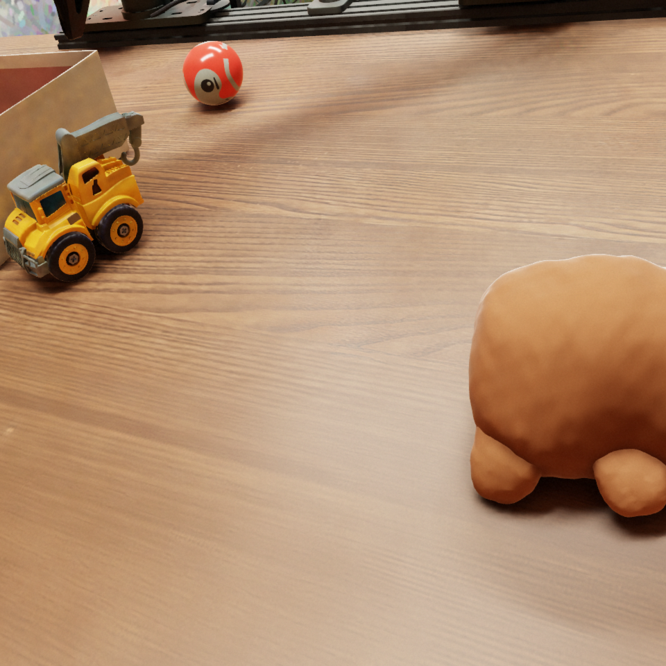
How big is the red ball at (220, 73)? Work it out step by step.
True size ≈ 5.9 cm
Edges: (182, 73), (243, 73)
Size in pixels = 243 − 182 = 61 px
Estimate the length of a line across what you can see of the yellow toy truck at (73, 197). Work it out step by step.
True size ≈ 10.2 cm
Edges: (73, 131), (73, 280)
Size in pixels = 280 − 131 = 149 px
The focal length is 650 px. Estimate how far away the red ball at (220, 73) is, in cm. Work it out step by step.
Distance from the camera = focal length × true size / size in pixels = 650 × 5.9 / 61 = 62.9 cm
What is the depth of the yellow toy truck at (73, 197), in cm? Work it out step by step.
Distance from the camera = focal length × true size / size in pixels = 650 × 10.2 / 149 = 44.5 cm
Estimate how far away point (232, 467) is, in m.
0.306
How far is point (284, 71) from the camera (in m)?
0.681
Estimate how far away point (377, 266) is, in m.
0.400
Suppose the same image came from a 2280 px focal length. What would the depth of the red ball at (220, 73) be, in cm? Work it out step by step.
Distance from the camera = focal length × true size / size in pixels = 2280 × 5.9 / 61 = 220.5 cm
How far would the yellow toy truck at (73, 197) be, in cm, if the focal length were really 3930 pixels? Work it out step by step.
Distance from the camera = focal length × true size / size in pixels = 3930 × 10.2 / 149 = 269.0 cm
